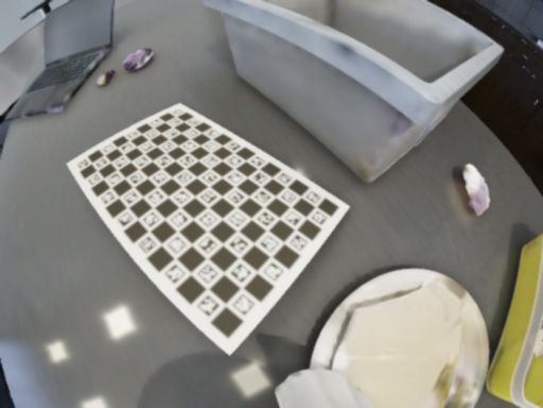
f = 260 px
How far away from the viewer does the laptop at (85, 50) sit in mm? 500
Does the point at (251, 137) appear closer to the camera than the point at (222, 206) in this picture? (Y/N) N
Could you estimate how far the point at (134, 248) is from the camera in mm? 206
Estimate how far from the lens the point at (277, 115) is. (in mm) 352
the point at (27, 162) vs the point at (48, 383), which is further away point at (27, 162)
